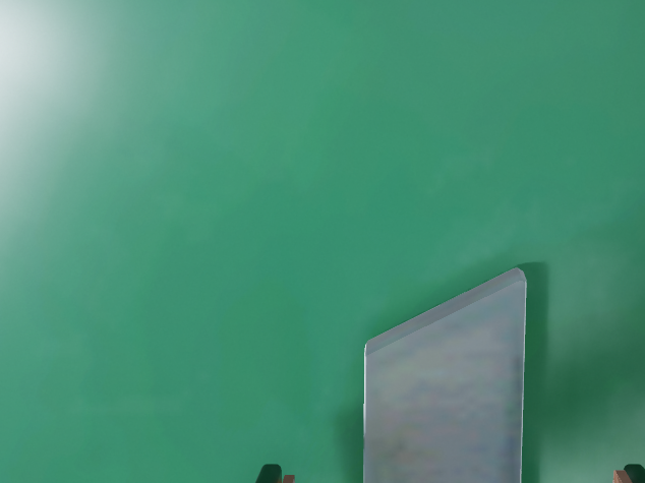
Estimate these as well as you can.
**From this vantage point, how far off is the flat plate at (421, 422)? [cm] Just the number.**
15.3

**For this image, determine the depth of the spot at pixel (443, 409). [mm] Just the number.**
151

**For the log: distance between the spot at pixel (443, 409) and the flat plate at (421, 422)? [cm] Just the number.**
0.5

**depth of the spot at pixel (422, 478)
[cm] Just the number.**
15.8

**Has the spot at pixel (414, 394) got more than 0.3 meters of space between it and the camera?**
No

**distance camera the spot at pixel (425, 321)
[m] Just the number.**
0.145

